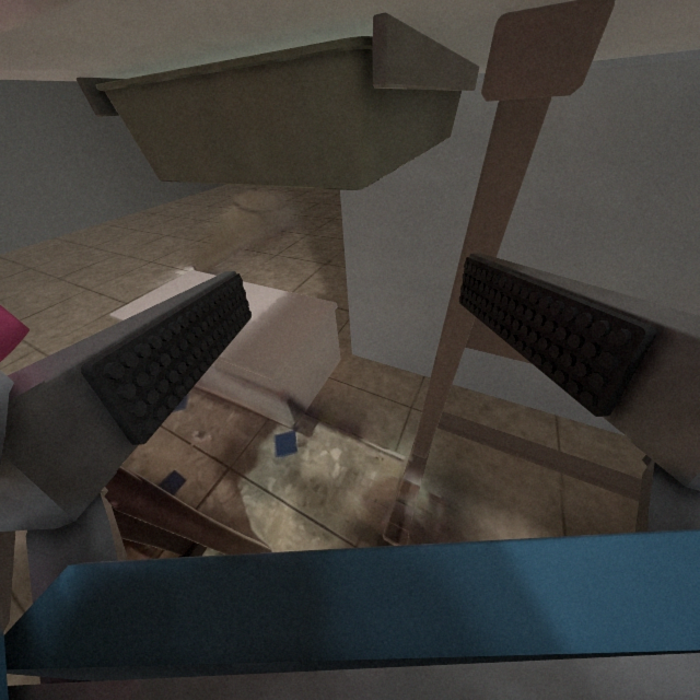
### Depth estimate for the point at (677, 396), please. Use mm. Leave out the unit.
41

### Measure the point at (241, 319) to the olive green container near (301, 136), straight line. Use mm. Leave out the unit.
116

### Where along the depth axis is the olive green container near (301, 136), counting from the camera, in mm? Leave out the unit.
144

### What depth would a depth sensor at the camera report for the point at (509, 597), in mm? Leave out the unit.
15

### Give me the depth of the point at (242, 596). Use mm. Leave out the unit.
16

